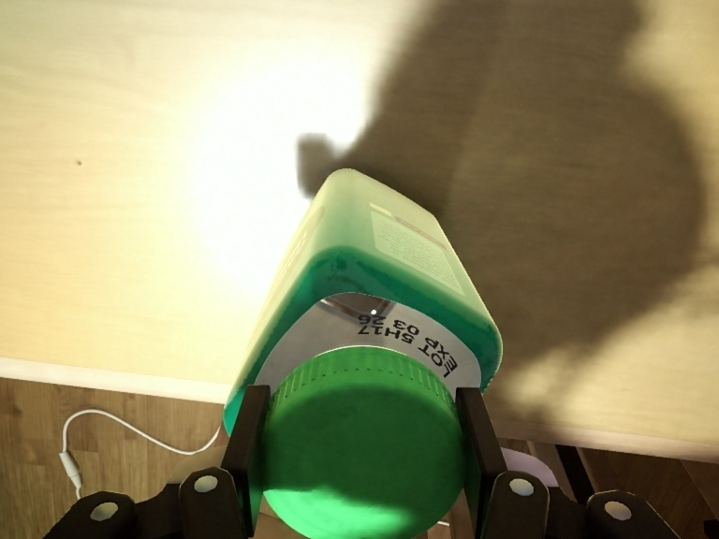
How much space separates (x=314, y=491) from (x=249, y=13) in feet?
0.81

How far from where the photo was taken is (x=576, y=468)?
84.8cm

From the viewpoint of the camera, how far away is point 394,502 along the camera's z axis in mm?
146

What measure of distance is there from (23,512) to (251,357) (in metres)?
1.66

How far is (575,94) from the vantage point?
0.967ft

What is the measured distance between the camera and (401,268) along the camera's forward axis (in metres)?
0.17

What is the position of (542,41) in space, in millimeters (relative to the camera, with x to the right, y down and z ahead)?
(100, -125, 285)

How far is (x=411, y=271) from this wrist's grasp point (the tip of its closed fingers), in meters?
0.05

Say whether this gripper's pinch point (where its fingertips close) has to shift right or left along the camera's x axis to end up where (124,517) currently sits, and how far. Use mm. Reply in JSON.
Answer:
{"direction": "left", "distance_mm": 49}

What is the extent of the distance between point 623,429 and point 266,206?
0.974 ft

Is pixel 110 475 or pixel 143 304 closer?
pixel 143 304

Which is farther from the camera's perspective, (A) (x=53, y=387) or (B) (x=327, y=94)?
(A) (x=53, y=387)

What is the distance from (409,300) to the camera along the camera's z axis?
160 mm

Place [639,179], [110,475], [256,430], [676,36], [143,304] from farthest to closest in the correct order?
[110,475] → [143,304] → [639,179] → [676,36] → [256,430]

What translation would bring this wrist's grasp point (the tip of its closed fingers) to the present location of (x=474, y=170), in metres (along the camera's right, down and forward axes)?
(0.067, -0.102, 0.145)

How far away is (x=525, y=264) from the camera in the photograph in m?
0.33

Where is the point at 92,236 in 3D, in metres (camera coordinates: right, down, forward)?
(-0.168, -0.021, 0.327)

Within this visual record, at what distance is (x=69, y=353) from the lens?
0.36 m

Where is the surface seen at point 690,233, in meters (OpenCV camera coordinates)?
(0.205, -0.022, 0.323)

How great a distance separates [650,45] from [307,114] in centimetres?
19.3

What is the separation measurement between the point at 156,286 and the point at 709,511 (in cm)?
164.4

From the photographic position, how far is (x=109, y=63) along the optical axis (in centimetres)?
29.1

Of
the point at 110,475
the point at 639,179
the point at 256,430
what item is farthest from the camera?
the point at 110,475

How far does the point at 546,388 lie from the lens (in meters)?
0.36

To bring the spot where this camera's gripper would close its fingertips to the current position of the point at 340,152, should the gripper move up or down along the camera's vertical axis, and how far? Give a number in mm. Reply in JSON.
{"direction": "up", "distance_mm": 112}

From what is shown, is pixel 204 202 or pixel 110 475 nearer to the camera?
pixel 204 202

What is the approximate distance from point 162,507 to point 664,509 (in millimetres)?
1661
